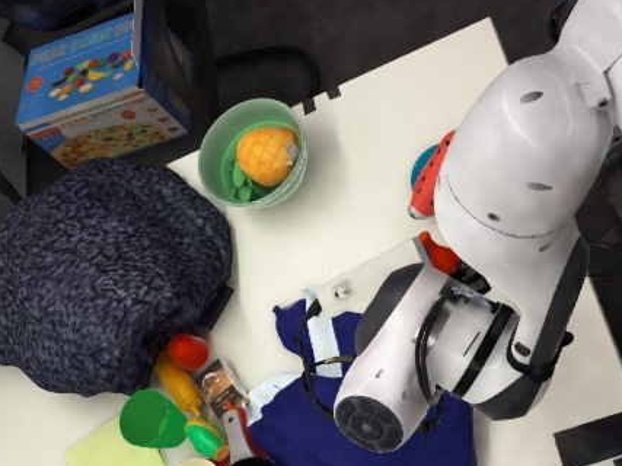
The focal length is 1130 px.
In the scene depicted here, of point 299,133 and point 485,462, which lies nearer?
point 485,462

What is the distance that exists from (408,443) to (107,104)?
101.6 centimetres

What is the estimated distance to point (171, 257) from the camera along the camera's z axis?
5.113ft

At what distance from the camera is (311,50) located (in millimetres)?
2720

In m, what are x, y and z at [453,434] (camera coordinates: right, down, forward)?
(0.172, 0.243, 1.353)

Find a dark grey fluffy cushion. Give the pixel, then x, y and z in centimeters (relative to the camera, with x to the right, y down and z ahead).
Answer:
[82,264], at (-31.0, 4.2, 153.9)

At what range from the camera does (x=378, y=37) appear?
265.2cm

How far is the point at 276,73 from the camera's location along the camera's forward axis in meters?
2.738

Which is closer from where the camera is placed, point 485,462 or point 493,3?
point 485,462

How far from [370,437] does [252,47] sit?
1.865m

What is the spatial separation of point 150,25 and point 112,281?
2.387 feet

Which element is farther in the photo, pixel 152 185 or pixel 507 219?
pixel 152 185

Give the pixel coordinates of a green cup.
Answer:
(158, 430)

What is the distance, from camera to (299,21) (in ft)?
9.082

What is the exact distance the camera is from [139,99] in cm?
208.0

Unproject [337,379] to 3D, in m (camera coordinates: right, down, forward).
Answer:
(0.033, 0.184, 1.421)

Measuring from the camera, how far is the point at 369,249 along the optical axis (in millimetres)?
1559

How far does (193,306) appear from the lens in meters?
1.512

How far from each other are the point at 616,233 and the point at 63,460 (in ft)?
3.863
